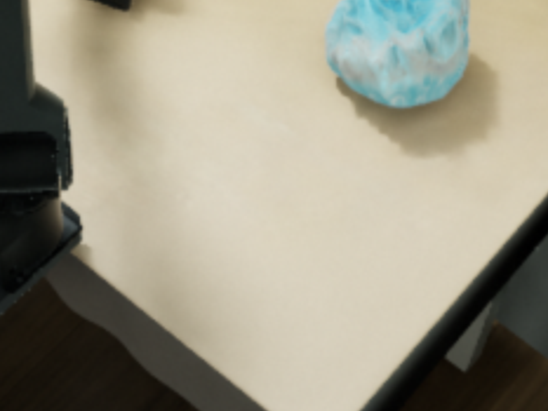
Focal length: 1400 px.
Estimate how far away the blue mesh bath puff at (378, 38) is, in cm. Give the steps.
Physical size ≈ 14.5 cm
Edges: (324, 38), (469, 38)
Size in pixels = 469 − 324 = 145 px
Distance from the camera = focal length × physical size / size in pixels = 1400 × 14.5 / 145 = 140.0 cm
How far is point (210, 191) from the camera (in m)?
1.370
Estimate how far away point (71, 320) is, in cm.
211.4
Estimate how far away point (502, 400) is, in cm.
202.7
